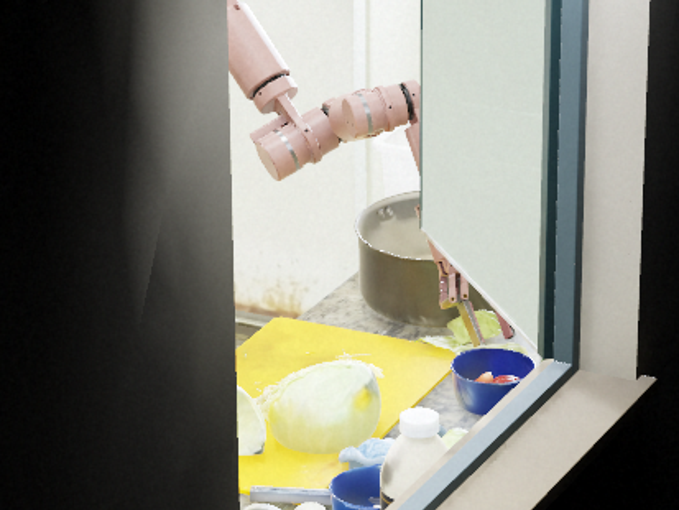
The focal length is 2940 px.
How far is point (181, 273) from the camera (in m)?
2.369
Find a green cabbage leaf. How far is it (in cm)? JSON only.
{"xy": [456, 326], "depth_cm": 400.5}
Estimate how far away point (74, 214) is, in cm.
220.1
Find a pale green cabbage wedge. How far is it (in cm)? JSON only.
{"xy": [313, 400], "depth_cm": 368.6}
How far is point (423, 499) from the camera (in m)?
3.110
